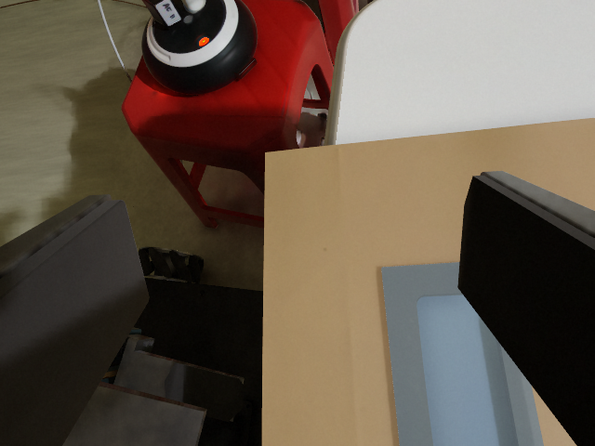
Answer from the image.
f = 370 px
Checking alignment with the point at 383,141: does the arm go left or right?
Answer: right
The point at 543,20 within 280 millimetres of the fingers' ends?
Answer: yes
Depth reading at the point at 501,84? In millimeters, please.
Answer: 191
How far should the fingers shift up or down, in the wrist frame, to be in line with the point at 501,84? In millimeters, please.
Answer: up: 23
